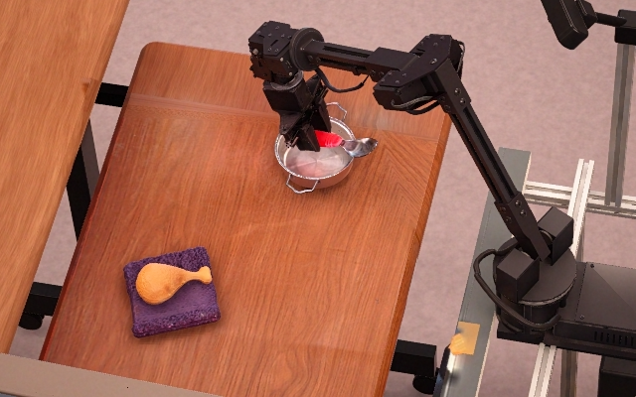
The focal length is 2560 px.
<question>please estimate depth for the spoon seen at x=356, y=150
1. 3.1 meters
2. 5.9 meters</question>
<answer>1.</answer>
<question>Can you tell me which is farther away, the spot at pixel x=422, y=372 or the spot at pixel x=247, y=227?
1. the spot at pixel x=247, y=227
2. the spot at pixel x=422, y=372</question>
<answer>2.</answer>
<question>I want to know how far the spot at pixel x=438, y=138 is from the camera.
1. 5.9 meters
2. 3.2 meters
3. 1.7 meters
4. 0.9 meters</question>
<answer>2.</answer>
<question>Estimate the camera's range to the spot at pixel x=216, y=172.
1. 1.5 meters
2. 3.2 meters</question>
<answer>2.</answer>
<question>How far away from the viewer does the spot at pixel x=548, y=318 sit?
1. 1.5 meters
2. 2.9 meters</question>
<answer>2.</answer>
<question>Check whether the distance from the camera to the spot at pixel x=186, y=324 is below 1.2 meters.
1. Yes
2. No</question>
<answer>2.</answer>
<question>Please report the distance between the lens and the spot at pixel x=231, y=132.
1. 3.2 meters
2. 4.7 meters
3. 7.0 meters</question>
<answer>1.</answer>
